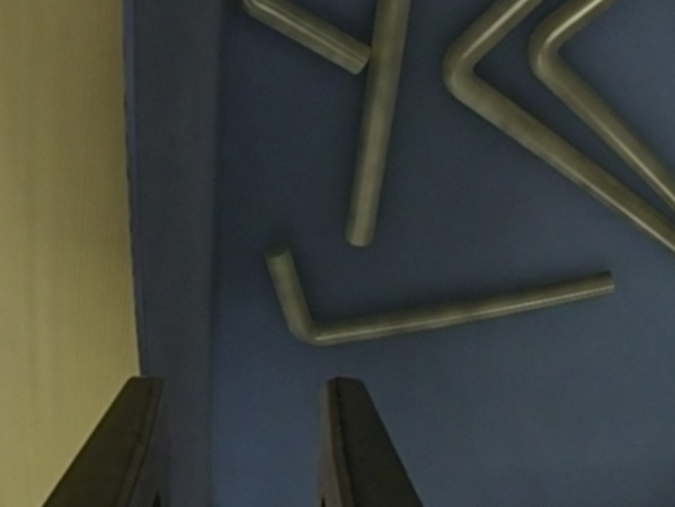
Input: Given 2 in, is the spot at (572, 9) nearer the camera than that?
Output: no
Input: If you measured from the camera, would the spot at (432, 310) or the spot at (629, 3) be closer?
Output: The spot at (629, 3) sits closer.
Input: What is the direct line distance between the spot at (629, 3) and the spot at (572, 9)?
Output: Just about 0.5 in.
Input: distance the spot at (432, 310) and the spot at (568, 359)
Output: Looks like 1.7 in.
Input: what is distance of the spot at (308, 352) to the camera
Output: It's roughly 6.9 in from the lens.
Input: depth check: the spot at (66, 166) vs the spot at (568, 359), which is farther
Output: I think the spot at (568, 359).
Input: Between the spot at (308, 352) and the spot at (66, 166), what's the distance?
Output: Best guess: 2.7 in.
